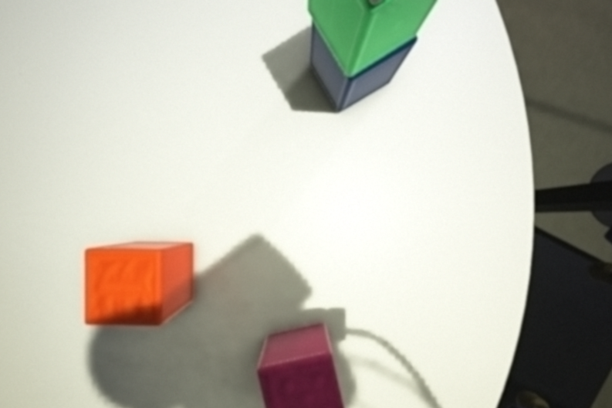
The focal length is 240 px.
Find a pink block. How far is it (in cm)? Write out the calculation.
Pixel: (312, 382)
Endpoints: (261, 392), (337, 374)
Apparent size = sqrt((337 - 261)^2 + (392 - 374)^2) = 78 px
Real size: about 5.2 cm
Depth = focal length * real size / apparent size = 240 * 5.2 / 78 = 16.0 cm
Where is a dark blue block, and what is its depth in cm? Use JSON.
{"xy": [345, 90], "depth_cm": 17.4}
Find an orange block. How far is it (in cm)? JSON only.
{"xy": [162, 270], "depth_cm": 16.4}
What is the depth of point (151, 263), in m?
0.162
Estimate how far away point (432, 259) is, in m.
0.212
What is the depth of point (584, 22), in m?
0.906
